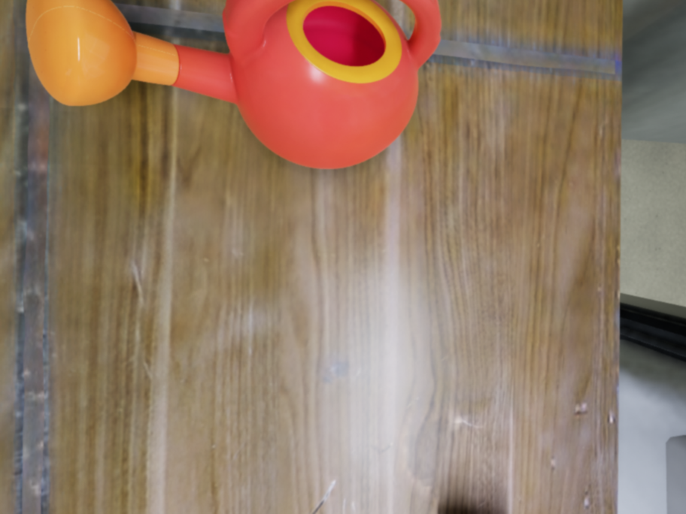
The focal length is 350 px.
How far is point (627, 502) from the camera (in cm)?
54.1
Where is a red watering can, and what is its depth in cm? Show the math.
Location: (317, 64)
Opposite edges: (40, 80), (436, 46)
Apparent size = √((436 − 40)² + (80 − 46)²) = 397 px
Actual size ≈ 20.1 cm
Distance = focal length × actual size ÷ apparent size = 350 × 20.1 ÷ 397 = 17.7 cm
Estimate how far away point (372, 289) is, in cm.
28.9
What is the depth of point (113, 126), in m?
0.258
